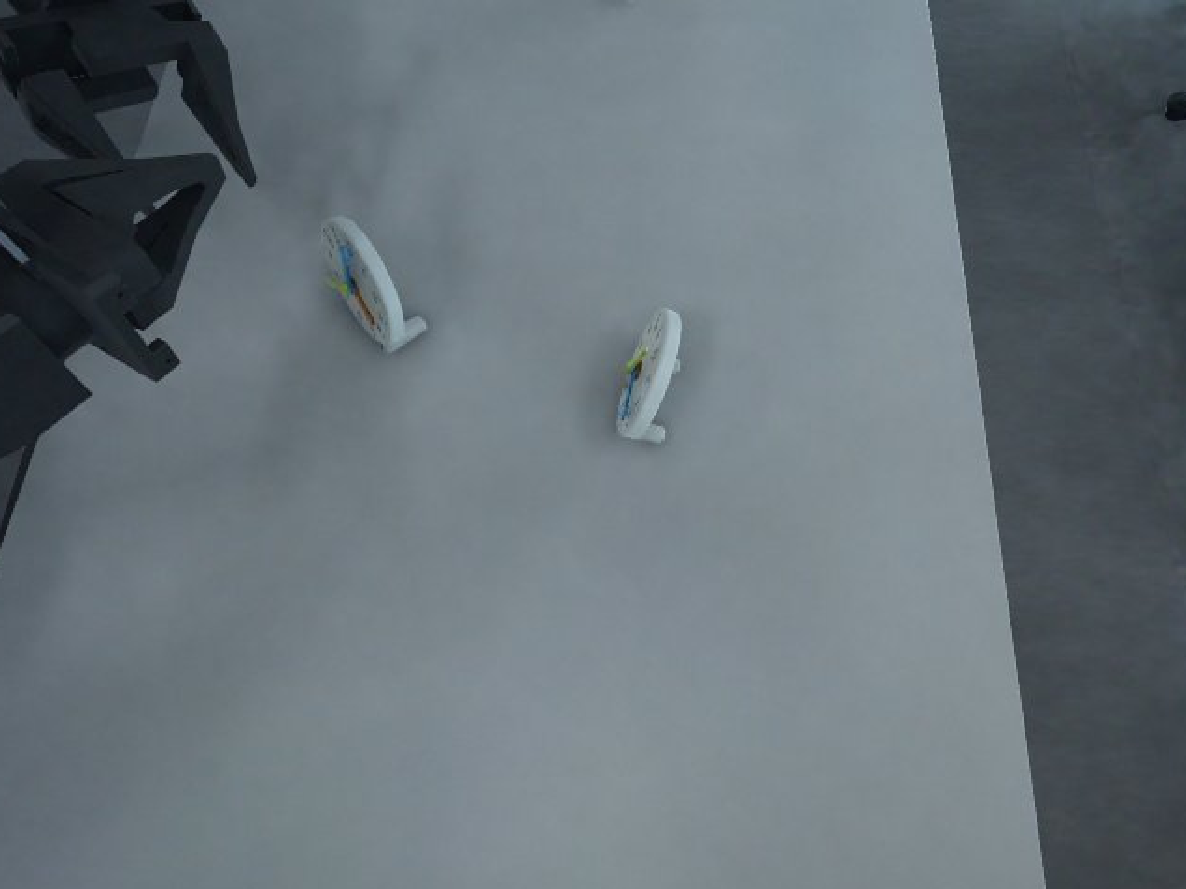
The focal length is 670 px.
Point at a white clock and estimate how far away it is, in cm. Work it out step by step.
Position in the image: (656, 366)
Edges: (637, 438), (666, 308)
Span in pixels = √((666 - 637)² + (438 - 308)²) = 133 px
Physical span ≈ 9.0 cm
Depth = focal length · physical span / span in pixels = 670 · 9.0 / 133 = 45.3 cm
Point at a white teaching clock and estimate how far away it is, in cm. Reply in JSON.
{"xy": [346, 241], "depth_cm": 45.6}
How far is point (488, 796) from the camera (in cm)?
42.5
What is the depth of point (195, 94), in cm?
42.9
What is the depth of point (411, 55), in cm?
61.6
